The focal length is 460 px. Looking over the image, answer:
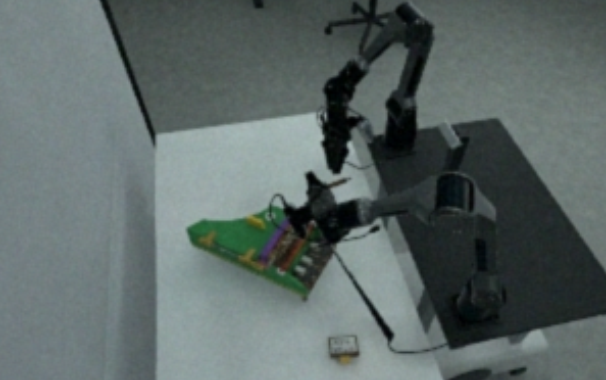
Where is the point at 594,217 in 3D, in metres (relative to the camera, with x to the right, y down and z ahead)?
(1.502, 0.139, 2.312)

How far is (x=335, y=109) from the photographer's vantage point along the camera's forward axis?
1.20 meters

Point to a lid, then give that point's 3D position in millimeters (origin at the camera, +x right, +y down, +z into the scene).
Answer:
[251, 231], at (-133, 110, 1233)

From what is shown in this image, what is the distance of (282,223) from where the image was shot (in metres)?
1.21

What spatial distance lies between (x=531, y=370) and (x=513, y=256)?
2.910 ft

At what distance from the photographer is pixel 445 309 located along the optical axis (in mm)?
1120

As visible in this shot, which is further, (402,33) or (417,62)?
(417,62)

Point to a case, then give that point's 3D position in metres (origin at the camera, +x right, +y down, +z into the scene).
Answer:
[270,268], at (-0.080, 0.197, 1.167)

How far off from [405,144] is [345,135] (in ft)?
1.15

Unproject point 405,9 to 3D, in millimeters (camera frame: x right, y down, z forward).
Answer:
(254, -447, 1161)

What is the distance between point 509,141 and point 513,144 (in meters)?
0.01

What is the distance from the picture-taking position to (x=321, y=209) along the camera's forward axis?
0.94 metres

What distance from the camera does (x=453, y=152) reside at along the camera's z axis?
1.14m

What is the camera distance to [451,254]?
122.6 centimetres

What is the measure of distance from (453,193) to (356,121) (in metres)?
0.44

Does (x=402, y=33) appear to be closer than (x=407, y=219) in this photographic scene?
Yes

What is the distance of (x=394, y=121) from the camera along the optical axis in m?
1.39

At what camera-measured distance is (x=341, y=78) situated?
1.22 meters

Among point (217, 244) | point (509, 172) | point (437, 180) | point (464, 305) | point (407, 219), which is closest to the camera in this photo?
point (437, 180)
